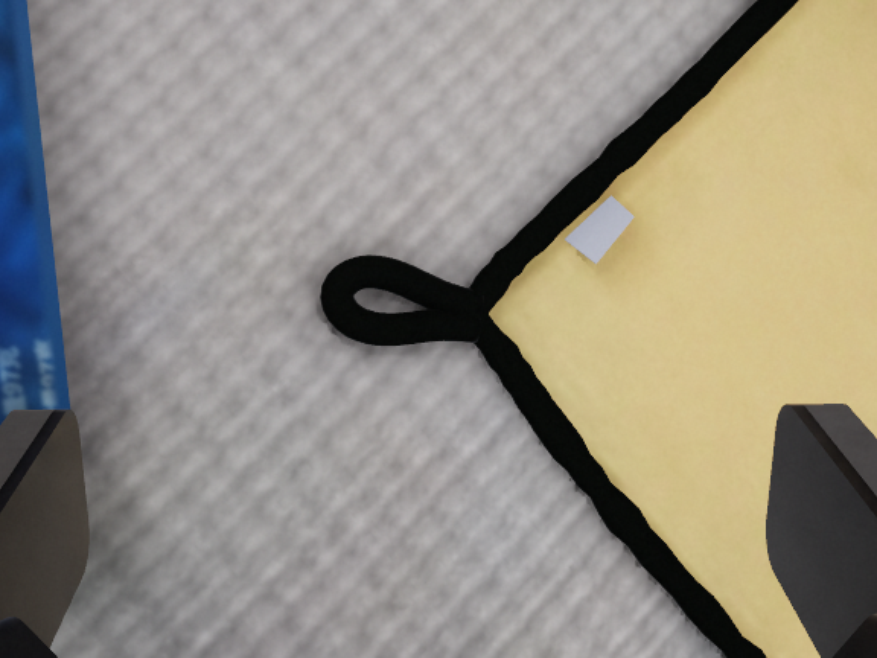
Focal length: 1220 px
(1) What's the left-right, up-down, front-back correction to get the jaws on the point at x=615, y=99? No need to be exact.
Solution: right: 5 centimeters, up: 2 centimeters and forward: 19 centimeters
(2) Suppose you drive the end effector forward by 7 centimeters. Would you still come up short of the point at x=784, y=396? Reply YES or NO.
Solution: YES
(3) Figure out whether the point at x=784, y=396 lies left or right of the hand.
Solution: right
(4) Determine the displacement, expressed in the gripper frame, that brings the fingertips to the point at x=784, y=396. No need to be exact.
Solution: right: 10 centimeters, down: 6 centimeters and forward: 16 centimeters
